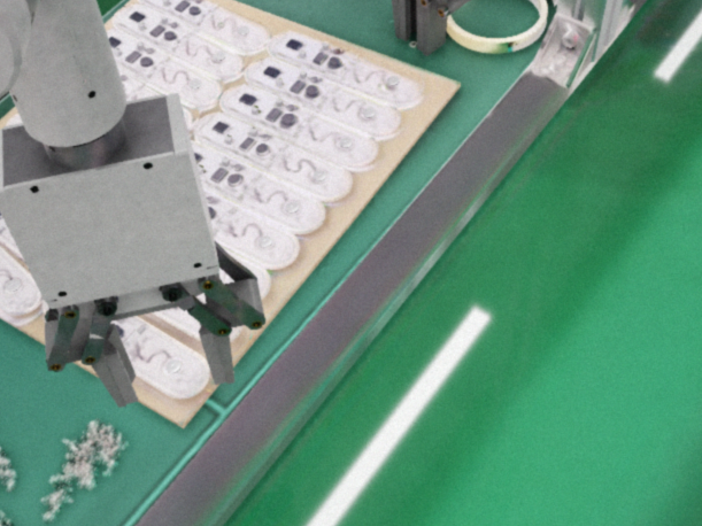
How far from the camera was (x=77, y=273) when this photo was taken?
525 millimetres

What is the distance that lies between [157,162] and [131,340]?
0.949ft

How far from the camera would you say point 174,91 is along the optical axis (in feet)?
2.905

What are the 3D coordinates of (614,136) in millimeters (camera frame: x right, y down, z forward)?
(210, -102, 869)

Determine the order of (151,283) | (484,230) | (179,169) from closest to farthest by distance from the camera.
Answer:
(179,169), (151,283), (484,230)

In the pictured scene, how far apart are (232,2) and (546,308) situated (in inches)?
15.82

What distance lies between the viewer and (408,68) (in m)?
0.889

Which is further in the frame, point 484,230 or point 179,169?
point 484,230

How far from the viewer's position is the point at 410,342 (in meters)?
0.761

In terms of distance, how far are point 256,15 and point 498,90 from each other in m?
0.225

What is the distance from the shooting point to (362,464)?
2.325 feet

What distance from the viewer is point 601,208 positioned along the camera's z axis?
827 mm

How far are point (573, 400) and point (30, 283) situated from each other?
39.3 cm

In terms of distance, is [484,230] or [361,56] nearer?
[484,230]

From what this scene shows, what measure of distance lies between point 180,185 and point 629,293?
1.330 ft

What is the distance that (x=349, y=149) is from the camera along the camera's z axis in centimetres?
83.4

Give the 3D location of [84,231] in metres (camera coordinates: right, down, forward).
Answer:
(-0.126, -0.015, 0.501)

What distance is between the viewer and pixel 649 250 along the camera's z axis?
803mm

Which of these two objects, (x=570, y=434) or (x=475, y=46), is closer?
(x=570, y=434)

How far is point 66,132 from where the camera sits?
0.445 m

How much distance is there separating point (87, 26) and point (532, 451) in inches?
16.85

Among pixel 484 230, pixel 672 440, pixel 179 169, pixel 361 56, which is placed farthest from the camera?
pixel 361 56

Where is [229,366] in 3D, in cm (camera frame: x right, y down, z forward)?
(-7.2, 6.2, 63.6)
